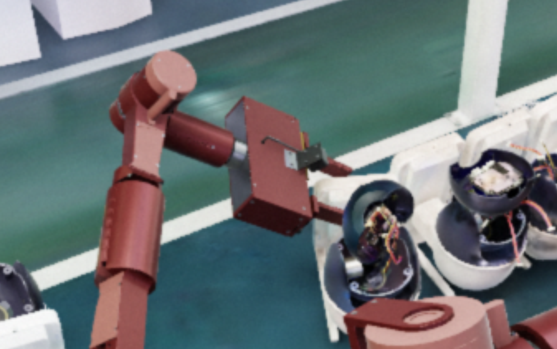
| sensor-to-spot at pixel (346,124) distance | 1.8 metres |
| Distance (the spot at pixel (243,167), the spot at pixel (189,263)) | 0.3 metres |
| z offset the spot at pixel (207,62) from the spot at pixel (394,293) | 0.7 metres |
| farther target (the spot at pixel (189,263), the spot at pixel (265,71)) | the spot at pixel (265,71) |
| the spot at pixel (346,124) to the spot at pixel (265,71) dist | 0.2 metres |
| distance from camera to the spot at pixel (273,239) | 1.5 metres |
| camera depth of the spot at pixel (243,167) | 1.3 metres |
